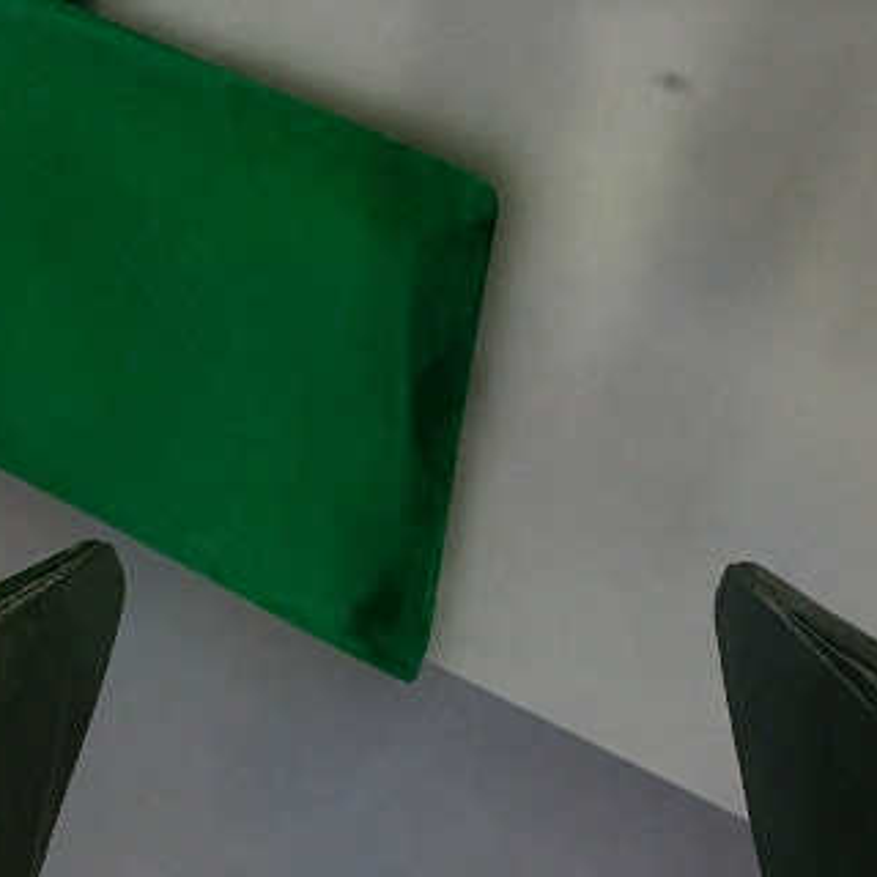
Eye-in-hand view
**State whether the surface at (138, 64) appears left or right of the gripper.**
left

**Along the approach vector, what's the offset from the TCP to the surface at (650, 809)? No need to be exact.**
5 centimetres

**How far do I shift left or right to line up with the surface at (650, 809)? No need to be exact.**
7 centimetres to the right

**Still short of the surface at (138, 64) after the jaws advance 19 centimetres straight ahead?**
no

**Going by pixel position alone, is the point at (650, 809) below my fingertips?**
yes

